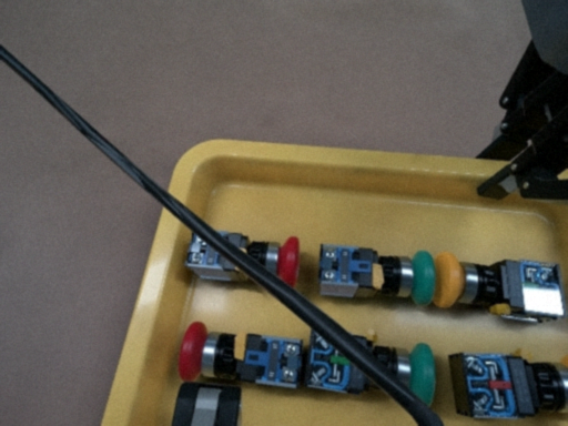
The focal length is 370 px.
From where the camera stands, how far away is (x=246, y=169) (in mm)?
309

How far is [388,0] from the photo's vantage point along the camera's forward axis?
0.525m

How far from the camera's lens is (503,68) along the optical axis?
18.28 inches

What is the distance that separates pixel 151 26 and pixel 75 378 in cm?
43.3

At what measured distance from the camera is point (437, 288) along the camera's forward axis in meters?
0.255

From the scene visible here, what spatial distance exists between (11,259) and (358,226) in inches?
12.60

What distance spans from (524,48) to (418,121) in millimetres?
201

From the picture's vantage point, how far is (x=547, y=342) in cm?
25.8

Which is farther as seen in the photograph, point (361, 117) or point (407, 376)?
point (361, 117)

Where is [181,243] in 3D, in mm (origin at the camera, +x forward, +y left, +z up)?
(280, 78, -23)

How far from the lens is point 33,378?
0.299 metres

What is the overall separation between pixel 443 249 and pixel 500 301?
2.26 inches

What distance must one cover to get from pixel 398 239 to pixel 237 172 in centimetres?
14.3

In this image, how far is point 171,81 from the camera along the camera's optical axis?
450 millimetres

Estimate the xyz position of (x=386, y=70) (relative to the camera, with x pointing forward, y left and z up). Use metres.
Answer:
(0.461, -0.128, 0.178)

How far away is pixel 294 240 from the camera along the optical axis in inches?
10.33

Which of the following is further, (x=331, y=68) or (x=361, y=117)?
(x=331, y=68)

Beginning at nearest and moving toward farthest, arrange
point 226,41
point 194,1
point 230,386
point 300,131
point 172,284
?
point 230,386, point 172,284, point 300,131, point 226,41, point 194,1

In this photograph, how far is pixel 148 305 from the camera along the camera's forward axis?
25.4 cm

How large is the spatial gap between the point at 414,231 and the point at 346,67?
0.853 ft

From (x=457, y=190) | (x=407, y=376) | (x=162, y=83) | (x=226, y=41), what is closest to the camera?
(x=407, y=376)

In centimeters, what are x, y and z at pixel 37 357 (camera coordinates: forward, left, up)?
(30.6, 20.4, -12.0)

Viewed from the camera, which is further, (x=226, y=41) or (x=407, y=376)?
(x=226, y=41)
